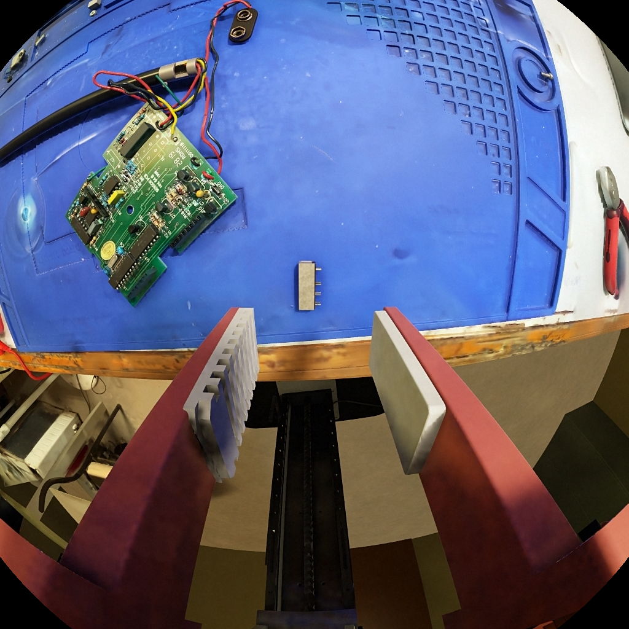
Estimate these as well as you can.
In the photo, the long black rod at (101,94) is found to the left of the gripper.
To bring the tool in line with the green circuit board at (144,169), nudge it left.
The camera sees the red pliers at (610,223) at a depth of 4.3 in.
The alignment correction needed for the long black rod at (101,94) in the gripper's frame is 4.1 in to the left and 4.3 in up.
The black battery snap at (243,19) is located 6.0 in from the end effector's fingertips.
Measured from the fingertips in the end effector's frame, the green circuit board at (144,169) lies 3.2 in to the left, 2.4 in up and 2.1 in forward.
